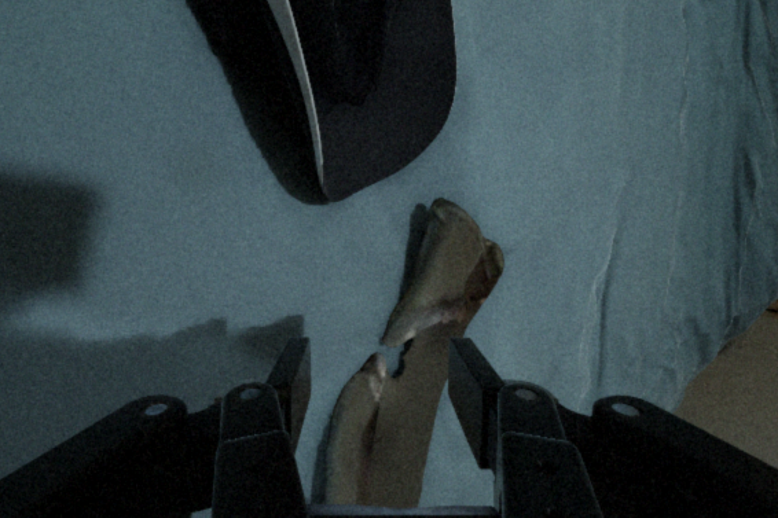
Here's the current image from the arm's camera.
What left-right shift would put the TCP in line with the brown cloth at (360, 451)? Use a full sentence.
Laterally, the brown cloth lies away from the gripper tips by 0.7 cm left.
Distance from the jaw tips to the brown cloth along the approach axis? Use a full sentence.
In the pointing direction, the distance still to close between the jaws and the brown cloth is 9.2 cm.
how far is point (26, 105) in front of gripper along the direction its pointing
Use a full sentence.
The forward distance from the fingertips along the tool axis to point (26, 105) is 1.7 cm.
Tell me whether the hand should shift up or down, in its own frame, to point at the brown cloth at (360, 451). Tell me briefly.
You'd move down.
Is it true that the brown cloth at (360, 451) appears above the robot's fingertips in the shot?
No.
